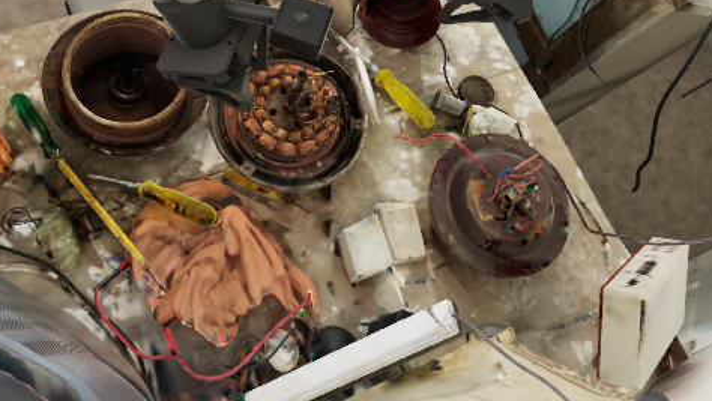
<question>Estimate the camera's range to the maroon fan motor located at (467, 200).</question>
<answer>79.5 cm</answer>
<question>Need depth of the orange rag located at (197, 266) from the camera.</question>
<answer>70.0 cm</answer>
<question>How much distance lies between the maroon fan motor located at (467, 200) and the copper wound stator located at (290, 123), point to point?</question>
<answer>23.5 cm</answer>
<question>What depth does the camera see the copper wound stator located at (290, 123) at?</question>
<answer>77.3 cm</answer>
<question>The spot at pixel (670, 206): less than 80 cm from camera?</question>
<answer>nope</answer>
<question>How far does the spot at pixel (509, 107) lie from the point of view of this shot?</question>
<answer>93.2 cm</answer>
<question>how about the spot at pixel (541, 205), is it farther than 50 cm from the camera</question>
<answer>yep</answer>
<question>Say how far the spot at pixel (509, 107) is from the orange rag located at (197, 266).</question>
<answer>50.2 cm</answer>
